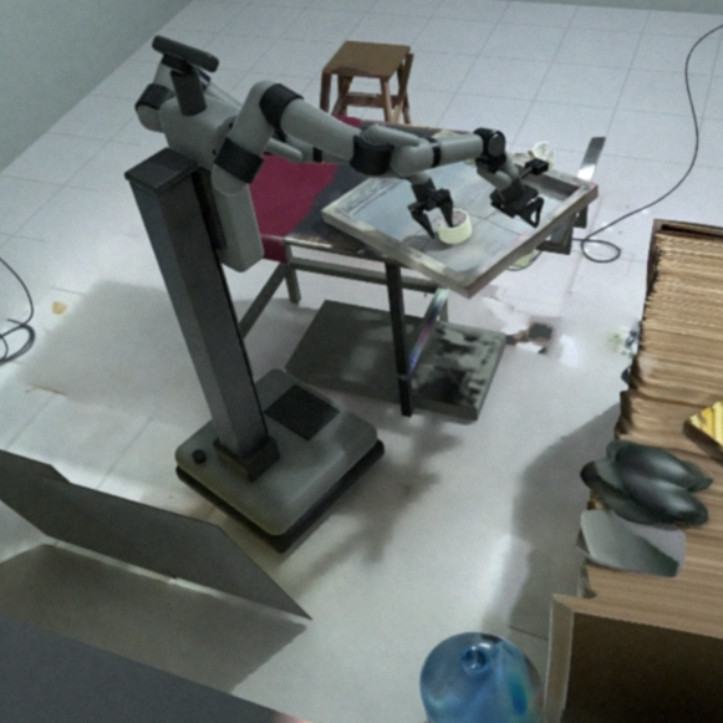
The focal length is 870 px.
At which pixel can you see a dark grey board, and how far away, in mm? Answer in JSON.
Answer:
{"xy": [218, 559], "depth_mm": 2109}

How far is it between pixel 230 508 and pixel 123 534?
44.3cm

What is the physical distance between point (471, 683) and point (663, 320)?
0.929 m

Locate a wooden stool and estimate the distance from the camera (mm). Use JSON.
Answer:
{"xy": [387, 56], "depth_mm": 3180}

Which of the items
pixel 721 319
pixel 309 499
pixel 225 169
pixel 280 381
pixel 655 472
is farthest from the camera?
pixel 280 381

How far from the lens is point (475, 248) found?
222.0 cm

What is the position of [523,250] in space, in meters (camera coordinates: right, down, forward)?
(0.400, -0.274, 2.139)

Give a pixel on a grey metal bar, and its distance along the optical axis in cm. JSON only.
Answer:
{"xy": [587, 168], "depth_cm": 234.9}

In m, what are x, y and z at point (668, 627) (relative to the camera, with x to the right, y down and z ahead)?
(0.519, 0.450, 1.454)

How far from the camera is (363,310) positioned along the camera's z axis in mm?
3254

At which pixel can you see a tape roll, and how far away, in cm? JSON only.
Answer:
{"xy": [461, 232], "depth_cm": 223.1}

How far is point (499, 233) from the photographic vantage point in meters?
2.241

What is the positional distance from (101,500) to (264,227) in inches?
36.32

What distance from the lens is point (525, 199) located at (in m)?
1.983

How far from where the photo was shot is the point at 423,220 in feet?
7.214

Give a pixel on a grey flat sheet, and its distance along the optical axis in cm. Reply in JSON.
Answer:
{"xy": [607, 533], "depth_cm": 159.3}

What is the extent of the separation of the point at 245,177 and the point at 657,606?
1172mm

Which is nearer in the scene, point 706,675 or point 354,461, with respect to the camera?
point 706,675

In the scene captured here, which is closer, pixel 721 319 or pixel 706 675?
pixel 706 675

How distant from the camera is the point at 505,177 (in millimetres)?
1952

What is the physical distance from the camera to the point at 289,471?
8.510 ft

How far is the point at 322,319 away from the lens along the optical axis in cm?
324.5
